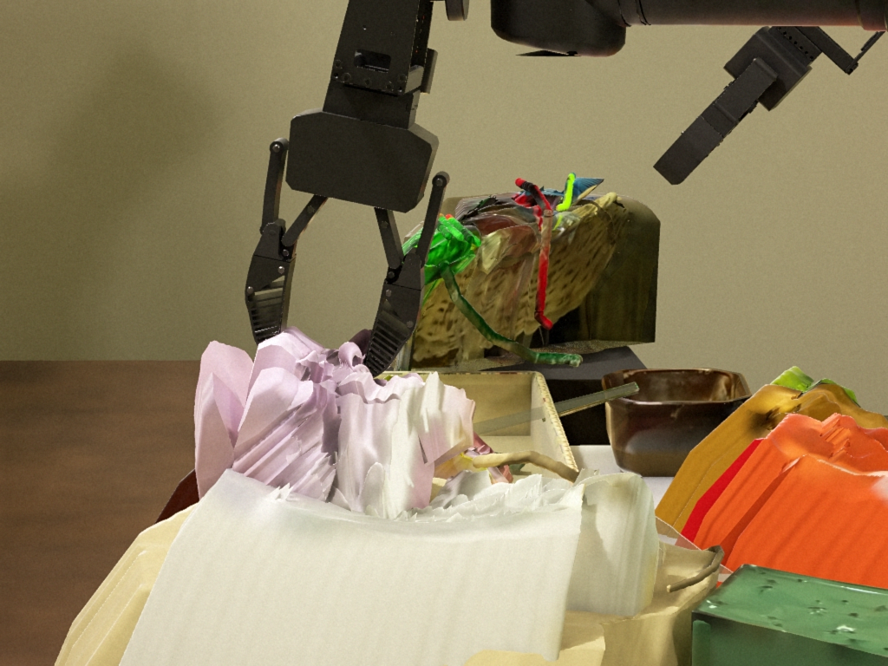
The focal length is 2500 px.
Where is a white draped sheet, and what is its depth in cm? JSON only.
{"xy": [264, 574], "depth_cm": 131.9}
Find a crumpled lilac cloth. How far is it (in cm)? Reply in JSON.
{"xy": [310, 416], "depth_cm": 137.8}
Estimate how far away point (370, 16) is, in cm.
136.9
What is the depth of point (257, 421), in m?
1.373
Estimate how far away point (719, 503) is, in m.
1.668
